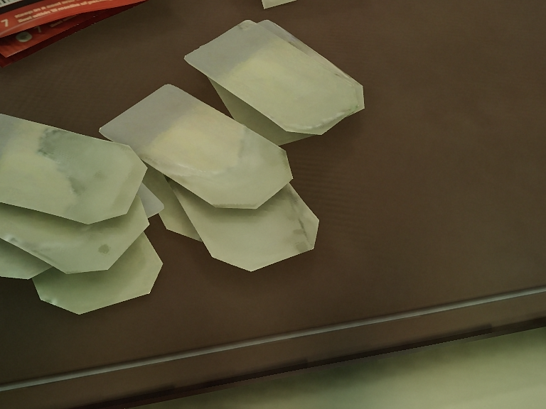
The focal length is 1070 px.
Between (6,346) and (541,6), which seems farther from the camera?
(541,6)

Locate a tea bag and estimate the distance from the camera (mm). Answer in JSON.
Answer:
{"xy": [228, 61], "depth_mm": 386}

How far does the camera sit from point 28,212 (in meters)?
0.32

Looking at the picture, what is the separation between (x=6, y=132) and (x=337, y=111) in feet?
0.38

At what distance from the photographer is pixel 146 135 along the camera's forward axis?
1.157ft

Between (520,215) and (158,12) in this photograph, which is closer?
(520,215)

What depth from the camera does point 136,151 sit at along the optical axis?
34.8 cm

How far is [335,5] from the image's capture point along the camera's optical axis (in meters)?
0.45

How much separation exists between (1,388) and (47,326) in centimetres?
2.6

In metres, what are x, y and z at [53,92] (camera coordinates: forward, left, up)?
(0.389, 0.080, 0.041)

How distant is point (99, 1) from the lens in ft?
1.32

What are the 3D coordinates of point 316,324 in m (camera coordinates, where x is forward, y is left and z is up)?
(0.327, -0.013, -0.037)

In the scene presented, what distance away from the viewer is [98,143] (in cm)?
34.0

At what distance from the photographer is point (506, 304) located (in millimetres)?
319

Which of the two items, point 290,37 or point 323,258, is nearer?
point 323,258

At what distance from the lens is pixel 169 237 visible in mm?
346

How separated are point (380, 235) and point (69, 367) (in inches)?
4.50

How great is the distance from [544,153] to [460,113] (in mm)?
35
